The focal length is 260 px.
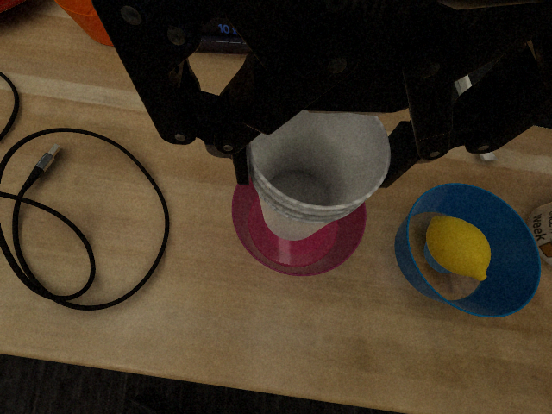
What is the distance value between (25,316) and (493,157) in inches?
19.90

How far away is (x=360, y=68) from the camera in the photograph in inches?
3.05

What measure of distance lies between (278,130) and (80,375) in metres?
1.33

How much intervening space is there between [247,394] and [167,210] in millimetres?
1065

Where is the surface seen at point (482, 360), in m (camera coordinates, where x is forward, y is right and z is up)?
(0.243, 0.190, -0.141)

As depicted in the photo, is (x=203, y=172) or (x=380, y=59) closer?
(x=380, y=59)

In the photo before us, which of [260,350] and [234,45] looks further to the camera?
[234,45]

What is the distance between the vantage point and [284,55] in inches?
2.91

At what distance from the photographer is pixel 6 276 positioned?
242mm

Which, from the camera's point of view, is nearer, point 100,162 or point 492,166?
point 100,162

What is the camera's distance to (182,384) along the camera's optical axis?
103.6 centimetres

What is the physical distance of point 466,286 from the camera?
0.27 meters

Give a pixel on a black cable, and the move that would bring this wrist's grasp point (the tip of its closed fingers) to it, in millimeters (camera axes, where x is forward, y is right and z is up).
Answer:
(42, 162), offset (98, -258, 28)

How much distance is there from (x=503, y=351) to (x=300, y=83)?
1.039ft

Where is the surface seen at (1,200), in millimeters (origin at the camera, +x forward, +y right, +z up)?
(266, -276, 7)

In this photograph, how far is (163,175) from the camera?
0.940 feet

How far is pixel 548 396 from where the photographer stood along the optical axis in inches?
9.28

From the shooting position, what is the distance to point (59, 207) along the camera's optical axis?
267 millimetres

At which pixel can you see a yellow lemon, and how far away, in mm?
[462, 254], 230 mm
